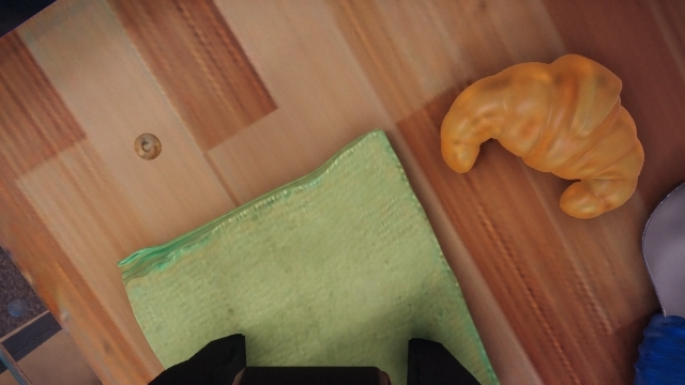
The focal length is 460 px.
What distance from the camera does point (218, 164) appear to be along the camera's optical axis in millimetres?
154

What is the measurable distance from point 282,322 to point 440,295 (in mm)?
53

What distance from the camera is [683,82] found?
0.151 metres

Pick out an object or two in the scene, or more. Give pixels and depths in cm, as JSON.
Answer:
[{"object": "orange toy croissant", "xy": [598, 144], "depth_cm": 13.0}]

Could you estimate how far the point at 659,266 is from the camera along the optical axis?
0.512 ft

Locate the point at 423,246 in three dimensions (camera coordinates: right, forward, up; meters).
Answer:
(0.026, 0.151, -0.018)

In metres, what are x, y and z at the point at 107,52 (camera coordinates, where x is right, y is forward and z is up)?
(-0.075, 0.149, 0.045)

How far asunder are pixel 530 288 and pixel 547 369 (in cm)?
3.1

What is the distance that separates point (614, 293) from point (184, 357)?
149mm

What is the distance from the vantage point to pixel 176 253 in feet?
0.496

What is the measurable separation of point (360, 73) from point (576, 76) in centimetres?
6.3

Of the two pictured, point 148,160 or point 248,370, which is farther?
point 148,160

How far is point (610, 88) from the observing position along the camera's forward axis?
12.6 cm

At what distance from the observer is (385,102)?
151 mm

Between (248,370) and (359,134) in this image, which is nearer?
(248,370)

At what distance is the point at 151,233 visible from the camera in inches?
6.19

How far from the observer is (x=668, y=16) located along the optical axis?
0.148 metres
